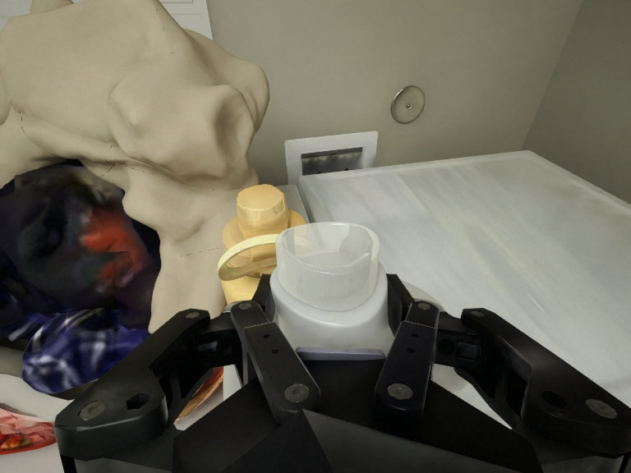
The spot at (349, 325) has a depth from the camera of 134 millimetres.
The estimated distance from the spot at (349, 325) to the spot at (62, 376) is 309 millimetres.
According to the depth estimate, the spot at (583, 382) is 87 millimetres from the camera.
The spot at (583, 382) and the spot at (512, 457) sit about 35 millimetres from each other.
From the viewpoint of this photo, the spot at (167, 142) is 243 millimetres away.
